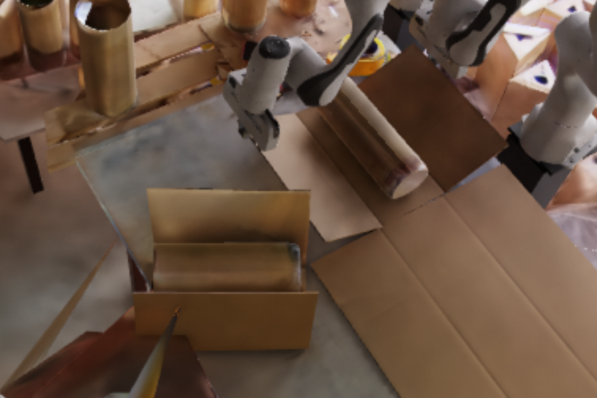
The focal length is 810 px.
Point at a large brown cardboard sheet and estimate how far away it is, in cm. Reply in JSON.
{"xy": [455, 266], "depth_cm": 191.0}
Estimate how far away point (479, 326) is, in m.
1.826
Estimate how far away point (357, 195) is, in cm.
200.9
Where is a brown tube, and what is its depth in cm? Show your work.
Position in the image: (379, 138)
Edges: (354, 156), (390, 124)
Apparent span = √((390 - 354)² + (156 - 124)²) = 48 px
Actual span ≈ 11.9 cm
Distance from the camera = focal length × actual span / apparent span = 810 × 11.9 / 48 = 200.8 cm
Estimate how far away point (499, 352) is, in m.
1.792
